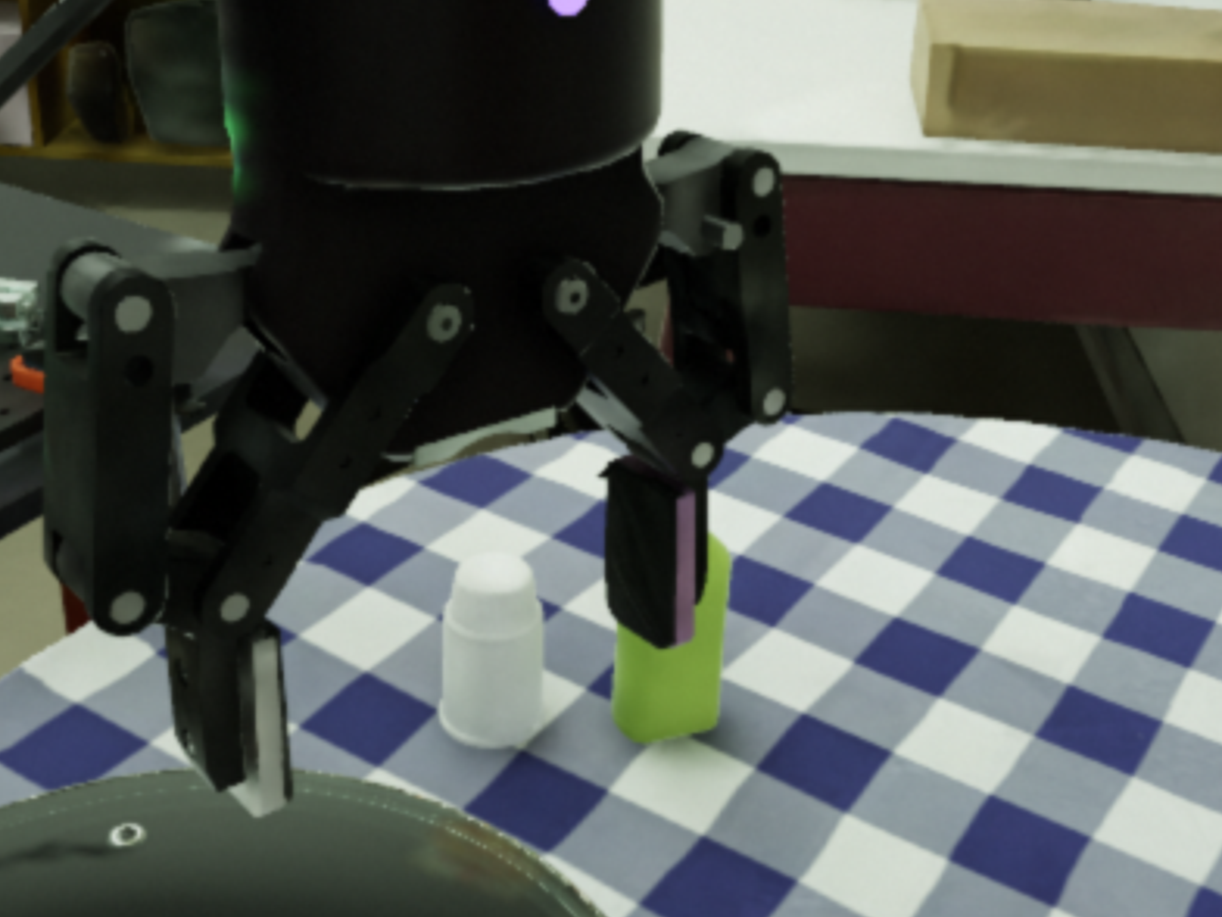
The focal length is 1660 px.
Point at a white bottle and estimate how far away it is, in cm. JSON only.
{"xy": [490, 687], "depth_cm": 65.3}
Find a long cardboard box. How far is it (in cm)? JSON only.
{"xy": [1173, 88], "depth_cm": 134.3}
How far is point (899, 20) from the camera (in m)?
1.710
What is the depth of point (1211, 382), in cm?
214.1
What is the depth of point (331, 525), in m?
0.808
